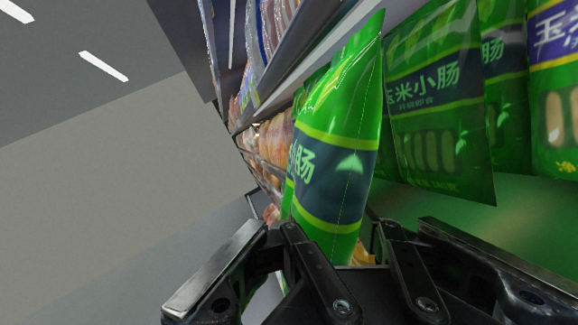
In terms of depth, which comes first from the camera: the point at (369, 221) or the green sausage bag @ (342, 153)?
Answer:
The green sausage bag @ (342, 153) is closer to the camera.
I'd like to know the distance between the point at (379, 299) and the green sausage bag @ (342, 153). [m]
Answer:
Close to 0.06 meters.
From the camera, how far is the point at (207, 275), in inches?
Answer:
The point at (207, 275) sits about 3 inches away.
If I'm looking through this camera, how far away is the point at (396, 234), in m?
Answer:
0.11 meters from the camera.
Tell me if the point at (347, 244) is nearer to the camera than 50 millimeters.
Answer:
No.
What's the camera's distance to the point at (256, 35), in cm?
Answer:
About 41 centimeters.
